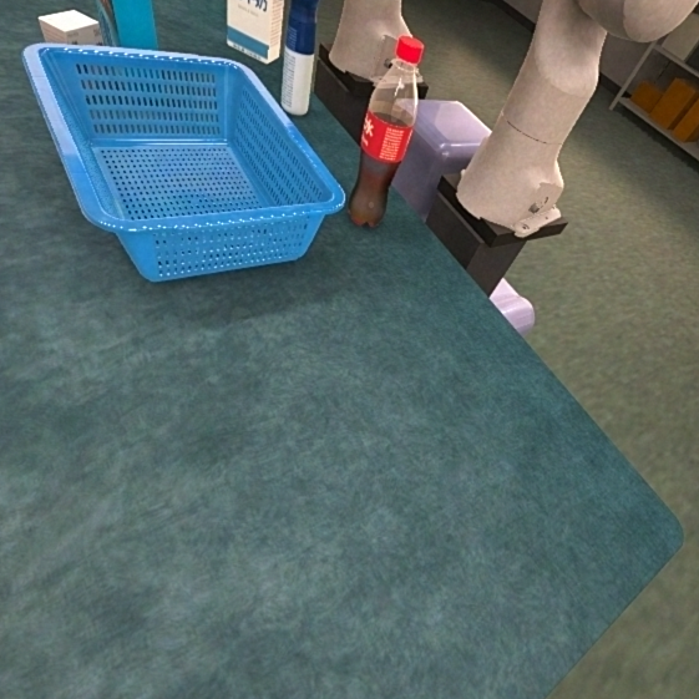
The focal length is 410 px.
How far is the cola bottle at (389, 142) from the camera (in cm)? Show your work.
Real size: about 6.0 cm
Edge pixels: (362, 136), (406, 147)
Apparent size = sqrt((406 - 362)^2 + (147 - 136)^2) = 45 px
Depth = focal length * real size / apparent size = 410 * 6.0 / 45 = 54.7 cm
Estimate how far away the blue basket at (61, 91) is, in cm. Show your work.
Real size: about 34.7 cm
Edge pixels: (94, 44), (260, 265)
Apparent size = sqrt((260 - 94)^2 + (265 - 44)^2) = 276 px
Depth = focal length * real size / apparent size = 410 * 34.7 / 276 = 51.5 cm
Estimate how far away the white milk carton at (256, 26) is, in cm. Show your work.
Real size: about 7.6 cm
Edge pixels: (226, 26), (281, 26)
Apparent size = 281 - 226 = 55 px
Depth = focal length * real size / apparent size = 410 * 7.6 / 55 = 56.7 cm
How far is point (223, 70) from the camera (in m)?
0.60
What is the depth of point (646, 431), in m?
1.65
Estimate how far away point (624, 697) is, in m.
1.07
